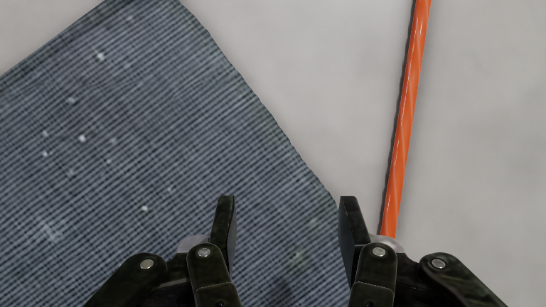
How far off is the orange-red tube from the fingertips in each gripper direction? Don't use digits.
right eighty millimetres; up sixty-nine millimetres; forward ninety-four millimetres
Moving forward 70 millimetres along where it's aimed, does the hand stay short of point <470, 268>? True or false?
false
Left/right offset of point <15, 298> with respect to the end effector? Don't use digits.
left one hundred fifty millimetres
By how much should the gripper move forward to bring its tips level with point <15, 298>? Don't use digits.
twenty-one millimetres
